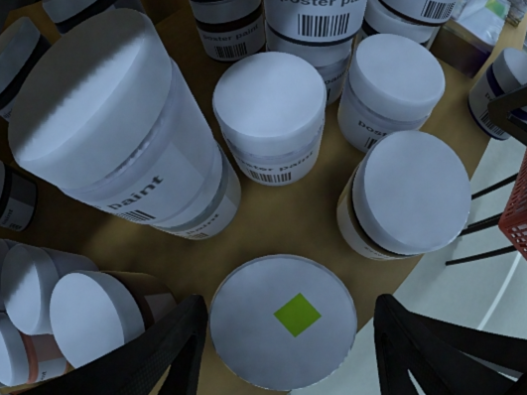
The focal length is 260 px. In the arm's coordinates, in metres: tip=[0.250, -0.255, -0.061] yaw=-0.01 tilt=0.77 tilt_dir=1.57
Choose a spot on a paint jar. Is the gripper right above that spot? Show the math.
Paint jar: at (9, 215)
Spot straight below the gripper: (291, 299)
Gap right in the image ≈ -0.201 m
Gap up in the image ≈ 0.020 m
Image right, in the arm's axes = (cos(yaw), sin(yaw)) = (cos(-0.01), sin(-0.01)) = (1.000, -0.010)
Image up, in the arm's axes = (-sin(yaw), cos(yaw)) = (0.010, 1.000)
Move = gap right · image right + gap up · image up = -0.201 · (1.000, -0.010) + 0.020 · (0.010, 1.000) = (-0.201, 0.022) m
Goal = tip + move = (0.250, -0.255) + (-0.201, 0.022) = (0.049, -0.233) m
Distance to move = √((-0.201)² + 0.022²) = 0.202 m
Lined up (within 0.02 m)? 0.202 ≥ 0.02, so no
